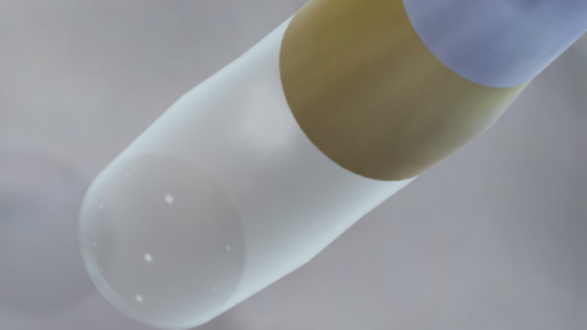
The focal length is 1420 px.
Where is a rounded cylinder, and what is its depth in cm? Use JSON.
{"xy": [330, 98], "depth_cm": 37.3}
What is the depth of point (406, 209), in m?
0.59
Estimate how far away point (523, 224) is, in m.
0.61
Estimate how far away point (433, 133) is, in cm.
36.5
